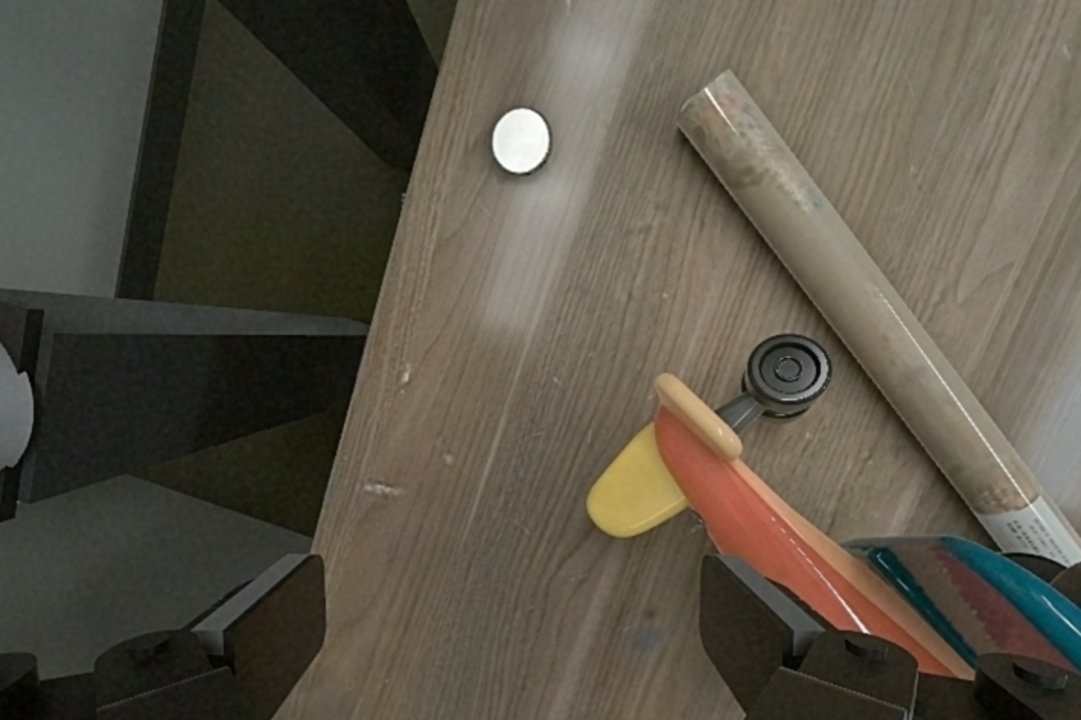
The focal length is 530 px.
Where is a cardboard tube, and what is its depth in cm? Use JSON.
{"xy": [818, 273], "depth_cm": 31.4}
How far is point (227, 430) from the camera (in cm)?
65.6
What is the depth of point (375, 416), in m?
0.382
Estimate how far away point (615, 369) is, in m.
0.364
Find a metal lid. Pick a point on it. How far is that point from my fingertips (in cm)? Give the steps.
Where the fingertips would meet: at (513, 586), depth: about 12.5 cm
Metal lid: at (524, 133), depth: about 33.3 cm
Ahead = object depth - fingertip depth = 33.3 - 12.5 = 20.8 cm
Right of the fingertips: about 0.4 cm
Down from the fingertips: about -22.1 cm
Straight-line distance = sqrt(ahead^2 + right^2 + down^2) = sqrt(20.8^2 + 0.4^2 + (-22.1)^2) = 30.4 cm
